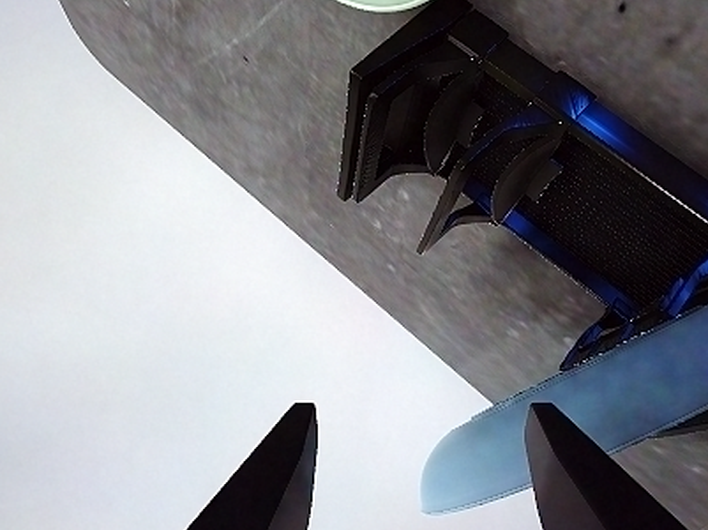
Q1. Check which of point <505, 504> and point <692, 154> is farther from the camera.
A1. point <505, 504>

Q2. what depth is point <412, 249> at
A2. 522 millimeters

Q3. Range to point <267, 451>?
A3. 91 millimeters

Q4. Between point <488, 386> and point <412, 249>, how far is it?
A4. 218 millimeters

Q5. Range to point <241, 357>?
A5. 673 millimeters

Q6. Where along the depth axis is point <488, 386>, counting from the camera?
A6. 639 millimeters

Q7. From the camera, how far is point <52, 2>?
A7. 842 millimeters

